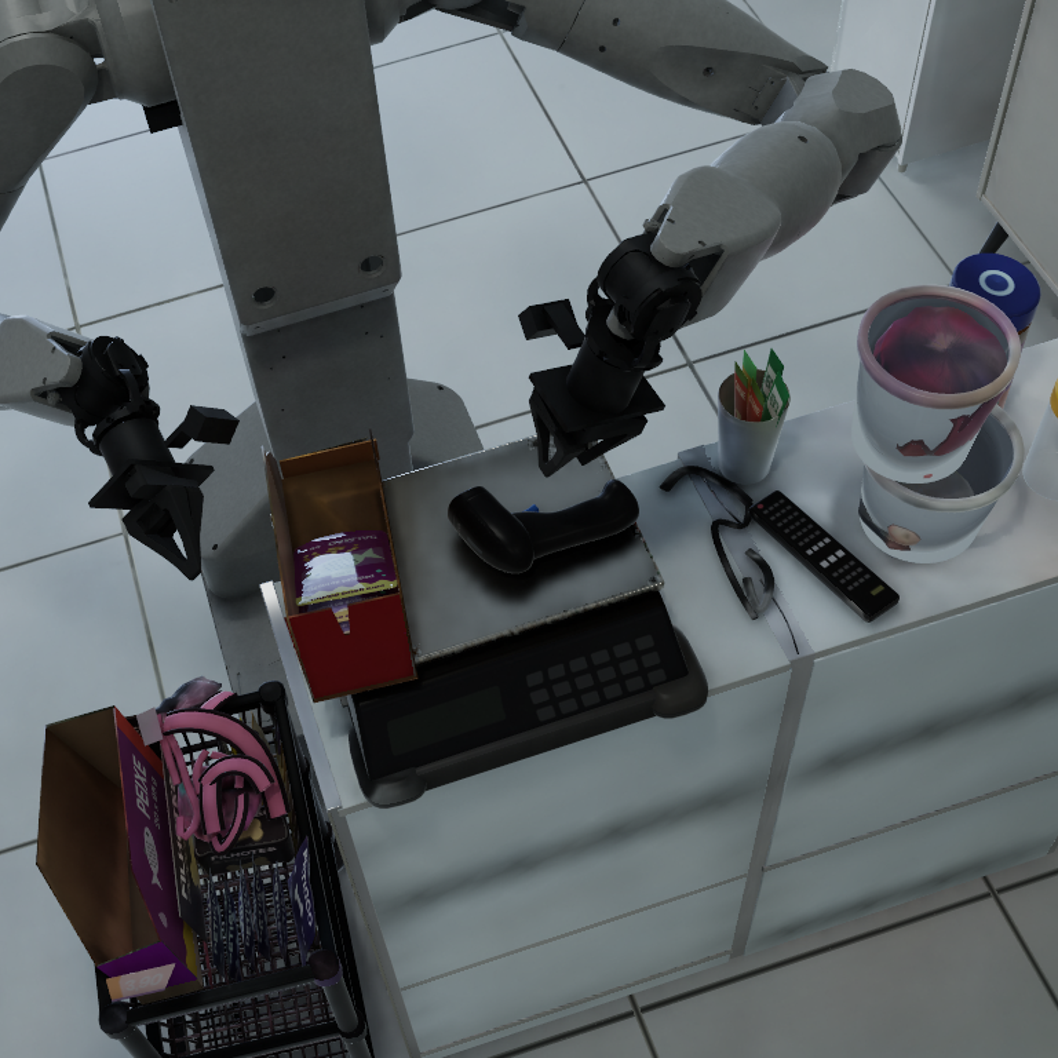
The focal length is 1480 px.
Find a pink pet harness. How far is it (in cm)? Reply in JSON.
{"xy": [245, 779], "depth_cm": 181.3}
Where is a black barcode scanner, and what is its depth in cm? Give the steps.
Position in the image: (576, 526)
Endpoints: (457, 531), (634, 522)
Apparent span = √((634 - 457)² + (531 - 522)²) = 177 px
True span ≈ 17.4 cm
Depth = focal length × true span / apparent span = 1480 × 17.4 / 177 = 145.5 cm
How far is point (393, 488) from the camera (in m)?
1.536
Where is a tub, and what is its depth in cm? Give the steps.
Position in the image: (898, 521)
Endpoints: (863, 530), (1023, 459)
Apparent span = √((1023 - 863)² + (530 - 459)²) = 175 px
True span ≈ 17.6 cm
Depth = focal length × true span / apparent span = 1480 × 17.6 / 175 = 148.8 cm
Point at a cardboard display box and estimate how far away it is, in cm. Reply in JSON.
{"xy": [318, 481], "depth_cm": 155.0}
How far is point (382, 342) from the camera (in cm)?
176.7
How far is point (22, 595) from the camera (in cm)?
274.2
